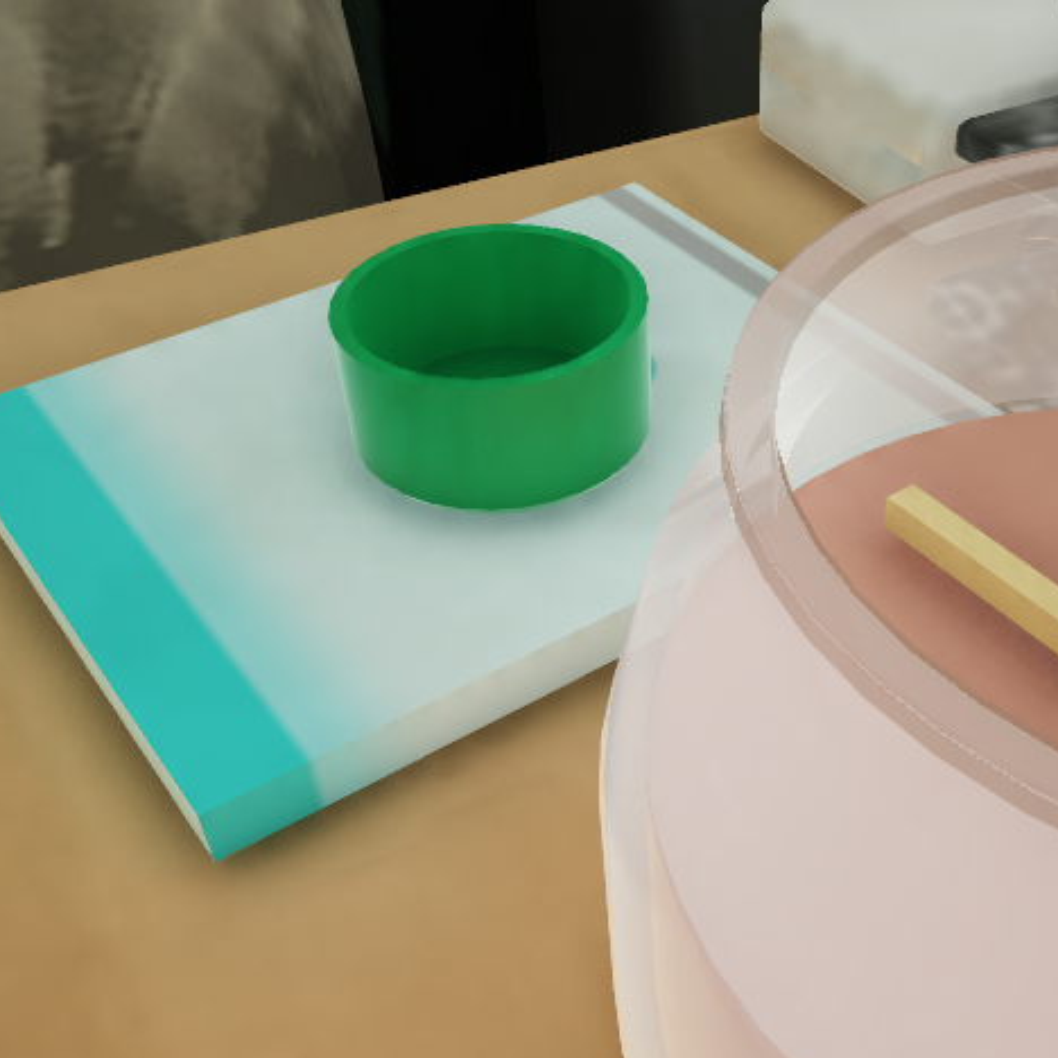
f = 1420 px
- width across the green bottle cap (m): 0.03
